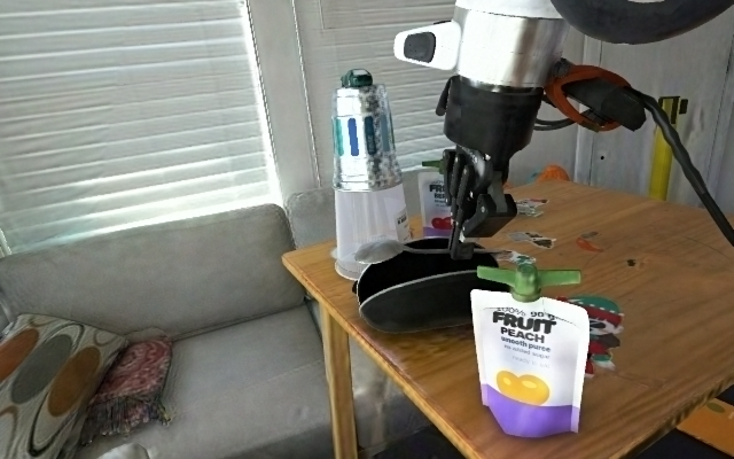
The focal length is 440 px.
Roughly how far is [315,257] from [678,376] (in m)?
0.458

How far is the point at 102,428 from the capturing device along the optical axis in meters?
1.112

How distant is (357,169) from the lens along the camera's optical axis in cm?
53.6

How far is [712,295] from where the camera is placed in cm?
46.8

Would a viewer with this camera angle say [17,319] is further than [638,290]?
Yes

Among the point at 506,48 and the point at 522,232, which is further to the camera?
the point at 522,232

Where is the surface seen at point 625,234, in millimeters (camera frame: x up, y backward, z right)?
(-7, -633, 373)

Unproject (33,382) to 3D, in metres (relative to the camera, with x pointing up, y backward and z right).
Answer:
(-0.358, -1.026, -0.779)

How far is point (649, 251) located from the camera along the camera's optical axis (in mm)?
576

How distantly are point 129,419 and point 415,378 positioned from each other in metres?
1.051

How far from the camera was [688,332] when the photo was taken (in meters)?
0.415

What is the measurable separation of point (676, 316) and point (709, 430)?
726mm

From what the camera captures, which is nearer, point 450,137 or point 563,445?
point 563,445

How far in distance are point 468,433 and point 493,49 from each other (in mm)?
282

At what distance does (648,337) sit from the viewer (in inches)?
16.25

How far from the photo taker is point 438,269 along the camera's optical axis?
1.717 feet

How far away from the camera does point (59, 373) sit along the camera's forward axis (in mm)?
1080
